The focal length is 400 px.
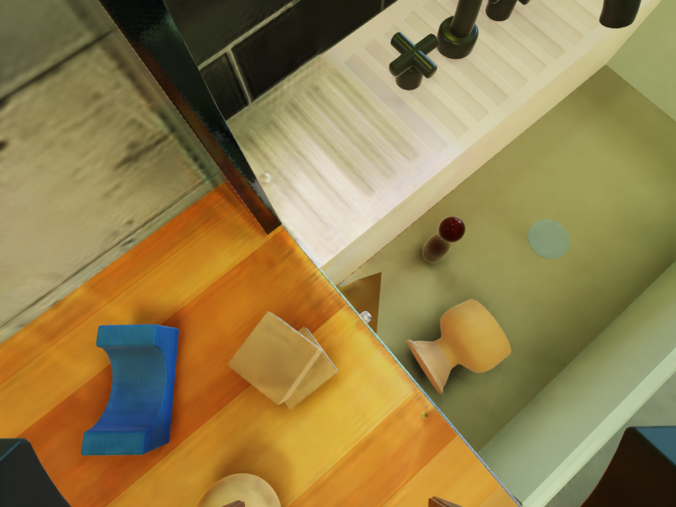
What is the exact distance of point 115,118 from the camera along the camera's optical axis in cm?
16.0

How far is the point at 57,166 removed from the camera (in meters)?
0.16

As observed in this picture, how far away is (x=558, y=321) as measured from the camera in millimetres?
311

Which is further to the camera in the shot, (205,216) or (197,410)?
(205,216)

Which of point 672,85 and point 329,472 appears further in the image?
point 672,85

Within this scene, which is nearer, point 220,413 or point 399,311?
point 220,413

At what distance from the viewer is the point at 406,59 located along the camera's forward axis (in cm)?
23.8

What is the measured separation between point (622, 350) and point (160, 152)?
303mm

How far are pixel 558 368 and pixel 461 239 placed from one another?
0.12m

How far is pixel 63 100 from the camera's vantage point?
14.0 cm

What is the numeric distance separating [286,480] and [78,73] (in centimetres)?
20.2

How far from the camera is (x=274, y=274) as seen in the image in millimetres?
233

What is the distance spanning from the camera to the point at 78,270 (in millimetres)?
222

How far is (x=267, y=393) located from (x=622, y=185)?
1.124ft

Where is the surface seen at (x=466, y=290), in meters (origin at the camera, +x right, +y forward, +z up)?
(0.104, 0.320, -0.030)

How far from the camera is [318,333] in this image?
0.22 metres

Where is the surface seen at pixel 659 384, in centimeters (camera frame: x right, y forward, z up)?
(17.2, 21.2, -7.0)
